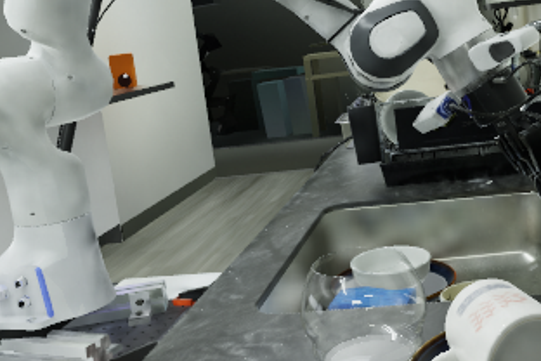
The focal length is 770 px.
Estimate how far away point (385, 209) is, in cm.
141.2
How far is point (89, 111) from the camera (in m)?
1.192
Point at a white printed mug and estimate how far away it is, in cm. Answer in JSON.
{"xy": [531, 339], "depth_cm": 58.3}
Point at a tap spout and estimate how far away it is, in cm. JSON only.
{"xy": [536, 25], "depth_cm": 111.7}
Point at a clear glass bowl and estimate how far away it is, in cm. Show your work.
Pixel: (338, 304)
Edge pixels: (299, 311), (426, 311)
Span in pixels = 426 - 299 = 127 px
Real span ≈ 11.8 cm
Depth = focal length × real span / span in pixels = 770 × 11.8 / 127 = 71.5 cm
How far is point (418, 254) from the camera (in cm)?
134.9
